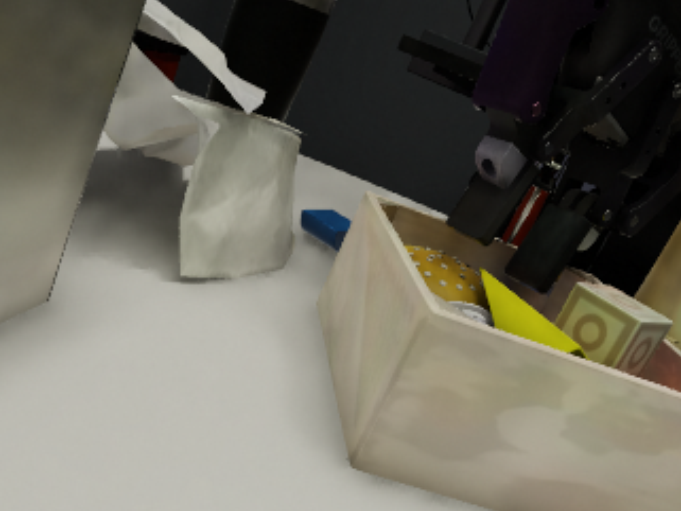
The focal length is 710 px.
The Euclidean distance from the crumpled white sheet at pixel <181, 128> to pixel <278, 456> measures 20.7 centimeters.
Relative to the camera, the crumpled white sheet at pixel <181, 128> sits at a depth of 37.6 centimeters.
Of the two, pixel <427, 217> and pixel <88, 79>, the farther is pixel <427, 217>.
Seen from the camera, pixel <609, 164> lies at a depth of 31.9 centimeters.
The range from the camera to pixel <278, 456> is 23.3 centimeters.
